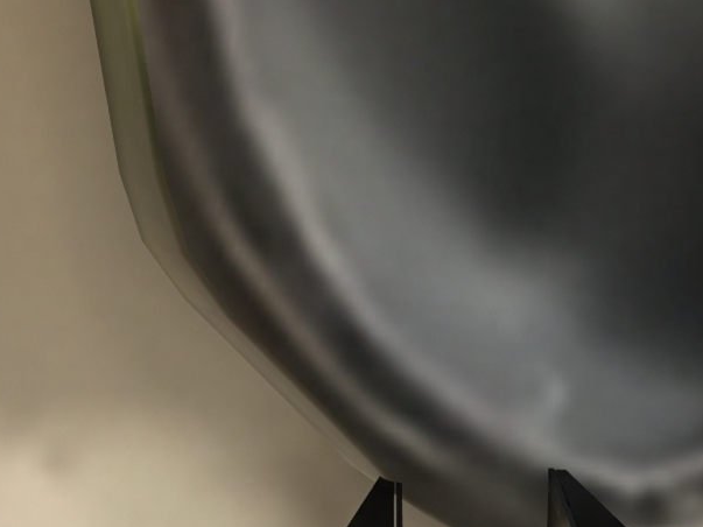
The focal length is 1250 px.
> What's the depth to point (205, 308), in cm?
about 13.1 centimeters
> From where this photo was taken, how far away is point (203, 183), in cm?
about 11.8 centimeters
> Camera distance of point (559, 9), in cm?
about 13.0 centimeters
